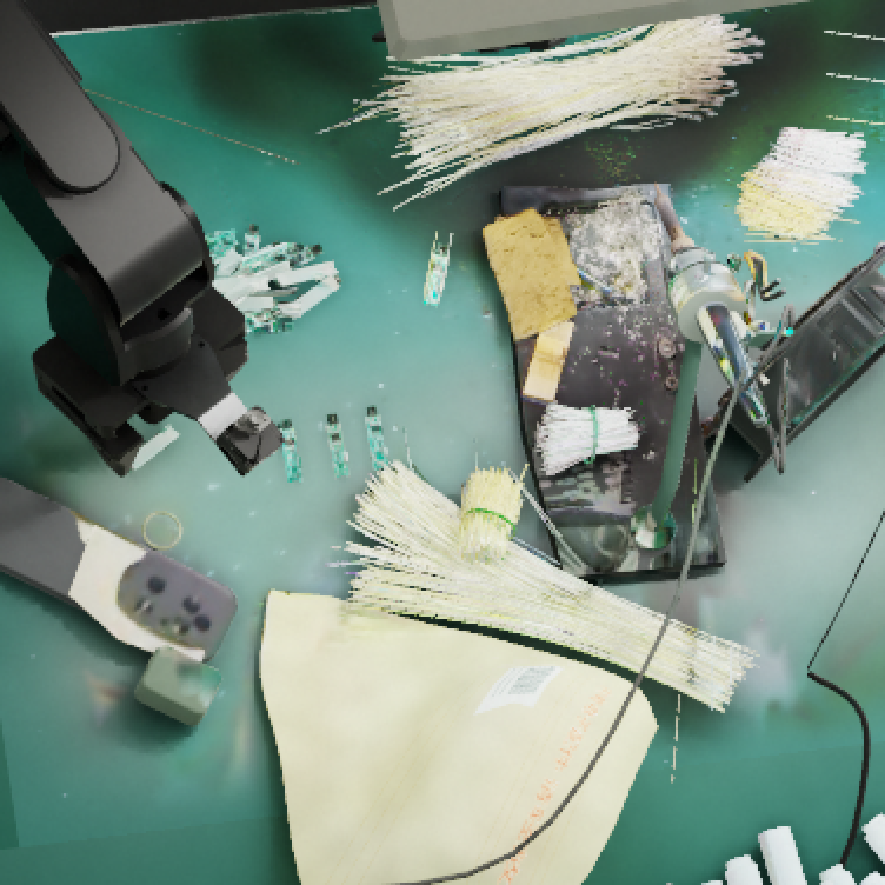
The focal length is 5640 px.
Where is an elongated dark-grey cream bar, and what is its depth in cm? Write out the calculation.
Location: (123, 594)
Endpoints: (78, 609), (116, 532)
Span in pixels = sqrt((116 - 78)^2 + (609 - 532)^2) = 86 px
True span ≈ 4.9 cm
Distance = focal length * true span / span in pixels = 5640 * 4.9 / 86 = 321.3 cm
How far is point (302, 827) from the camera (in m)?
3.068
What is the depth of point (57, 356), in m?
3.020
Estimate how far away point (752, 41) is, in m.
3.240
